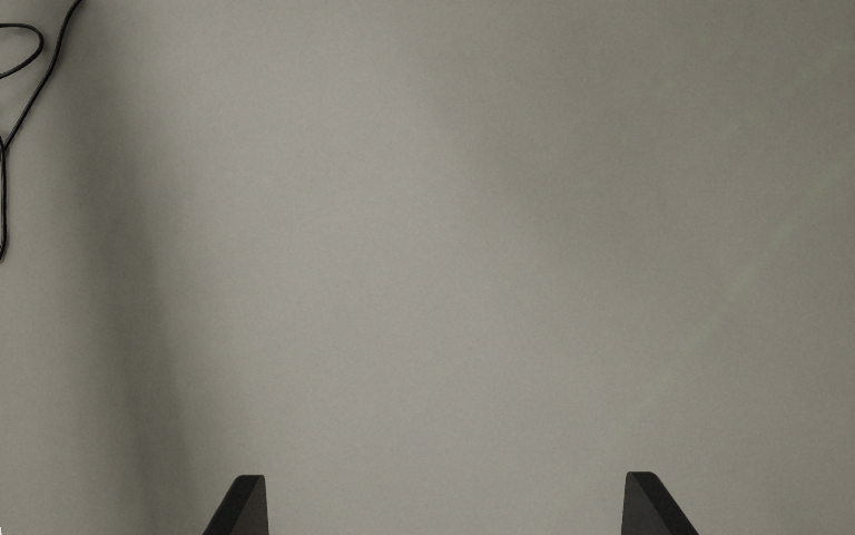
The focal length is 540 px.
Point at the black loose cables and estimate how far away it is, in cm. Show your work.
Pixel: (2, 249)
Opposite edges: (3, 141), (3, 254)
Size in the image = 254 − 141 = 113 px
Actual size ≈ 12.4 cm
Distance = focal length × actual size ÷ size in the image = 540 × 12.4 ÷ 113 = 59.3 cm
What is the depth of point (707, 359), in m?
0.375
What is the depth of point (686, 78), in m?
0.415
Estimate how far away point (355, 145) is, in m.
0.475
